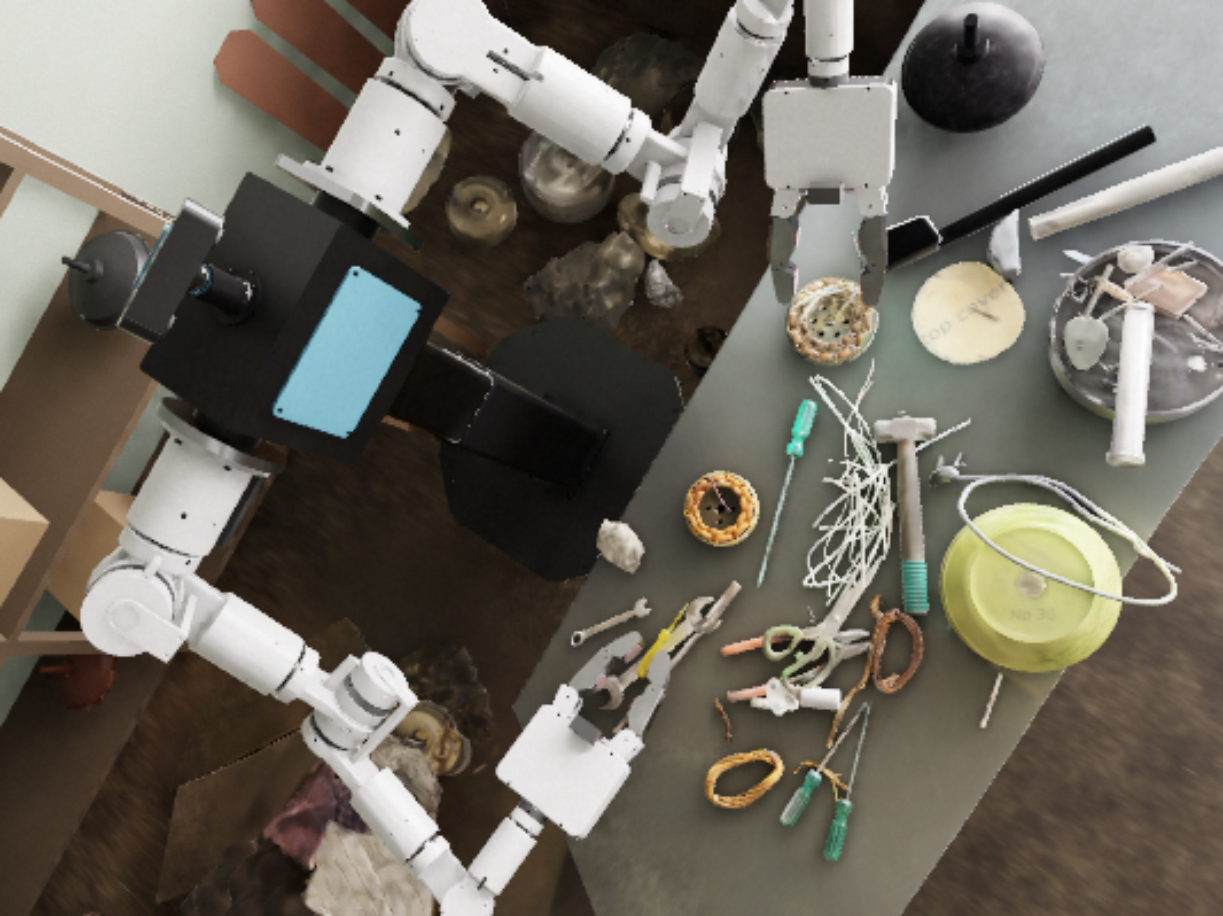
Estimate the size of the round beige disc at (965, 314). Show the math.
True size ≈ 14.9 cm
Edges: (929, 278), (1002, 351)
Size in pixels = √((1002 - 929)² + (351 - 278)²) = 103 px
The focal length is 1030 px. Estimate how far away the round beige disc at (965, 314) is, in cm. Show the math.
Distance = focal length × true size / size in pixels = 1030 × 14.9 / 103 = 149.0 cm
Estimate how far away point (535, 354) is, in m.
2.291
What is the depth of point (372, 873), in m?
2.302
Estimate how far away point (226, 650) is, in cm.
142.4
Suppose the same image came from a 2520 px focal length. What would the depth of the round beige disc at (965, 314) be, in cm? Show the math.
Distance = focal length × true size / size in pixels = 2520 × 14.9 / 103 = 364.5 cm
